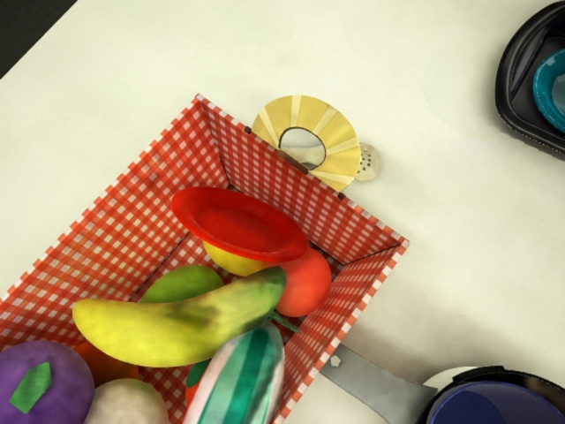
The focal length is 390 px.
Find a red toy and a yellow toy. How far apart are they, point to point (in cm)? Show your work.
Red toy: at (271, 233), depth ≈ 30.3 cm
Yellow toy: at (101, 321), depth ≈ 24.7 cm
Offset in the image plane ≈ 11.8 cm
Depth offset = 30.3 - 24.7 = 5.6 cm
Distance = √(offset in the image plane² + depth offset²) = √(11.8² + 5.6²) = 13.1 cm
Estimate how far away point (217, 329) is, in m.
0.24
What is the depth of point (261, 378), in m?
0.23
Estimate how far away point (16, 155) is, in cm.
39.1
